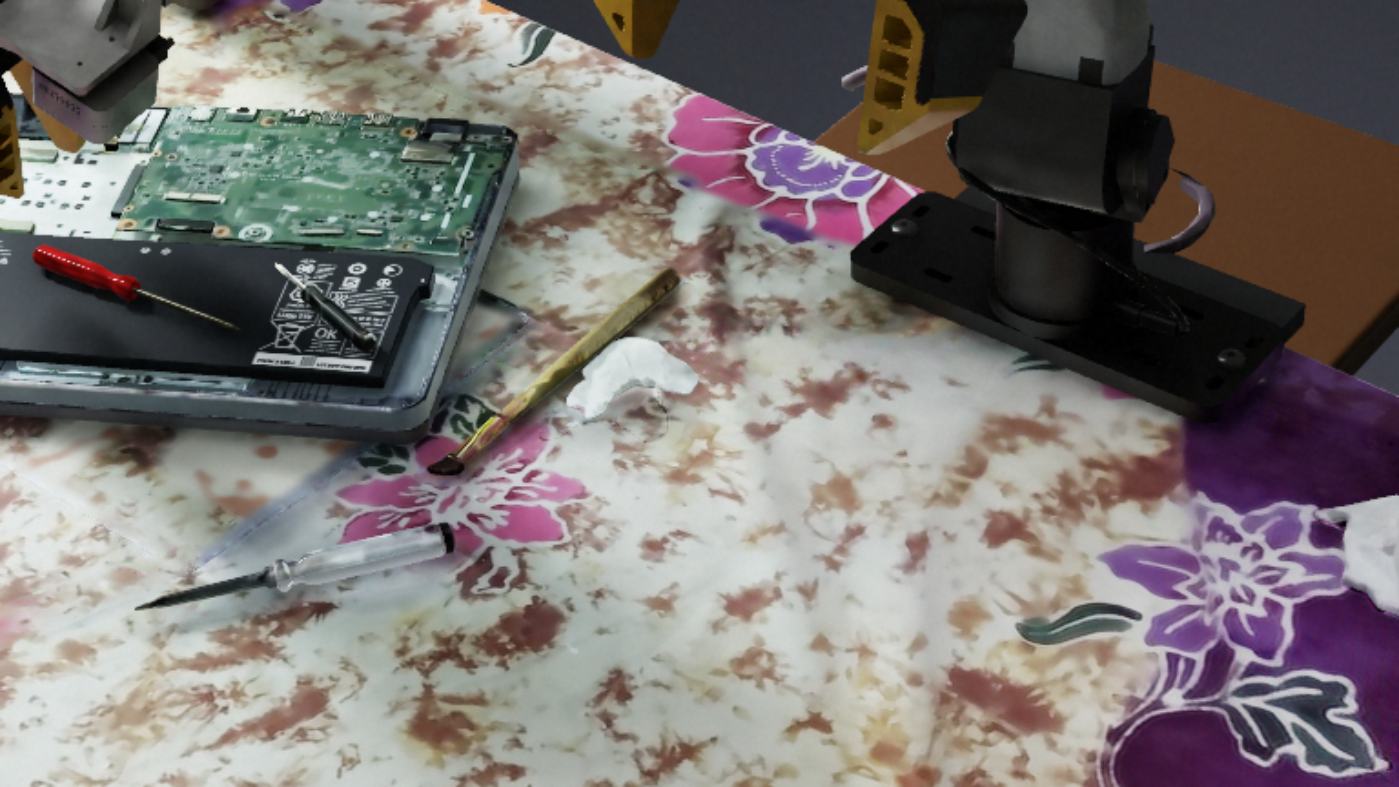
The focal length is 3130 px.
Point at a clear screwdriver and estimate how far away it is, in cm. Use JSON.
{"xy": [383, 547], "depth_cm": 132.0}
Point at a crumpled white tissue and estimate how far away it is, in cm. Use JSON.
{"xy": [629, 356], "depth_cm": 142.2}
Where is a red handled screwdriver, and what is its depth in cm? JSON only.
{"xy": [51, 263], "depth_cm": 144.8}
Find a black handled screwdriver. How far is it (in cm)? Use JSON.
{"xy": [348, 321], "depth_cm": 140.2}
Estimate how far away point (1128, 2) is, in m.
1.311
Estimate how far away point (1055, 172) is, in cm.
133.2
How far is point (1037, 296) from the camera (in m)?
1.403
